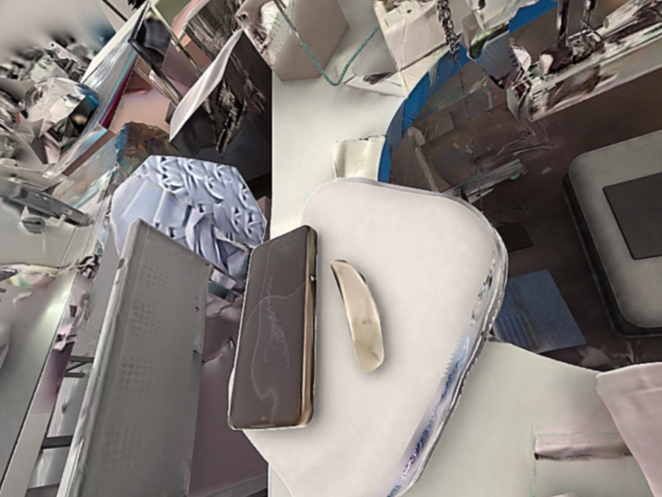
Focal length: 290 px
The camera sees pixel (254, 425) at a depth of 7.8 inches.
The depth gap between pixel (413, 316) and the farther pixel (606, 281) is 18.3 inches.
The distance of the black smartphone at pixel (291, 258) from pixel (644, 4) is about 13.5 inches.
